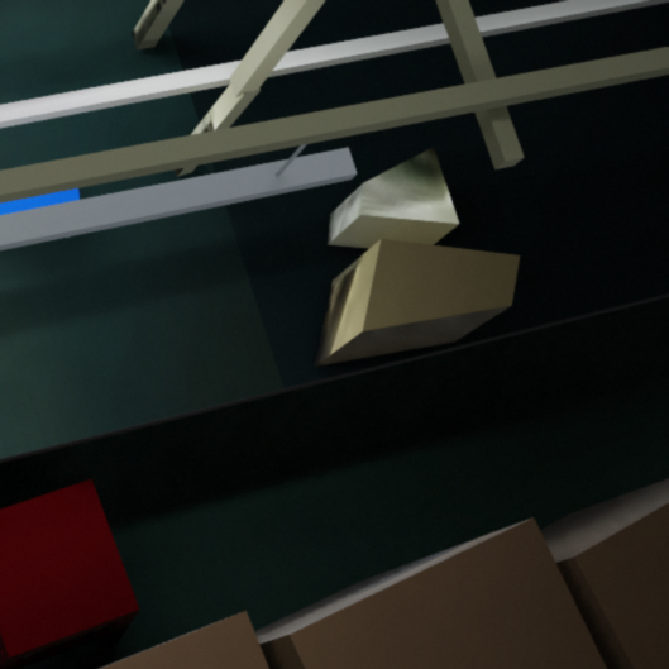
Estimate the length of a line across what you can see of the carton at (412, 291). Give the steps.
Physical size ≈ 37.8 cm
Edge pixels: (327, 306), (517, 273)
Size in the image = √((517 - 327)² + (306 - 273)²) = 193 px
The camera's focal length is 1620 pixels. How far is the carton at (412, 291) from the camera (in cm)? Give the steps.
Distance = focal length × physical size / size in the image = 1620 × 37.8 / 193 = 317.3 cm
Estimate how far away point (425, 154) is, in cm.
323.2
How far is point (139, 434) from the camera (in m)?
3.896
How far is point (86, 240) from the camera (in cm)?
317.7
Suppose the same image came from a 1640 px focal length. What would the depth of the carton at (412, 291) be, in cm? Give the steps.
Distance = focal length × physical size / size in the image = 1640 × 37.8 / 193 = 321.2 cm
